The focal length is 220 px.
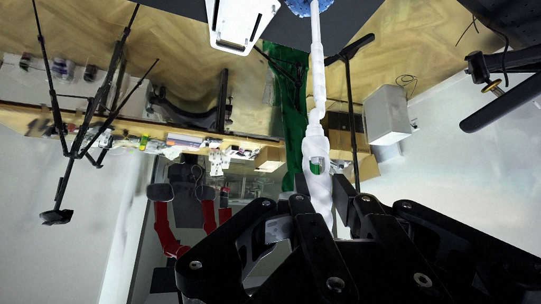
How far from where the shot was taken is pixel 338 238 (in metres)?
0.093

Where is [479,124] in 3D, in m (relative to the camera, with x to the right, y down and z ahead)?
(0.459, -0.060, 0.483)

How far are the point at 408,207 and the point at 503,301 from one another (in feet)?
0.148

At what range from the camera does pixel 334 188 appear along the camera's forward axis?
16.0cm

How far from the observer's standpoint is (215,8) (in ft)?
1.905

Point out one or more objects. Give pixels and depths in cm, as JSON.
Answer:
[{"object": "white plate", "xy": [238, 30], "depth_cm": 62.1}]

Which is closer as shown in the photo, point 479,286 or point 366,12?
point 479,286

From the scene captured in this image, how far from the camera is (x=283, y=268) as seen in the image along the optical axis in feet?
0.255

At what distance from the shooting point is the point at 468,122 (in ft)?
1.634

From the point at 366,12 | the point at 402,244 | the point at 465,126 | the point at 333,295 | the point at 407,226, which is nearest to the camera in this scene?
the point at 333,295

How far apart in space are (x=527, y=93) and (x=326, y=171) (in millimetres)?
531

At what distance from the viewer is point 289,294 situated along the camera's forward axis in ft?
0.223

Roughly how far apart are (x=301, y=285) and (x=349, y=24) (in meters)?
0.712

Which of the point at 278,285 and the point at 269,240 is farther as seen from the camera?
the point at 269,240

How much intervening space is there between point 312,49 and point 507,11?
57.4cm

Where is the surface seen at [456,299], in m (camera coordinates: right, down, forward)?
(0.056, 0.044, 0.066)

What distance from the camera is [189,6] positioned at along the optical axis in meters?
0.578

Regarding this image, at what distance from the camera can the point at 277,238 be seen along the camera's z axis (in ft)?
0.386
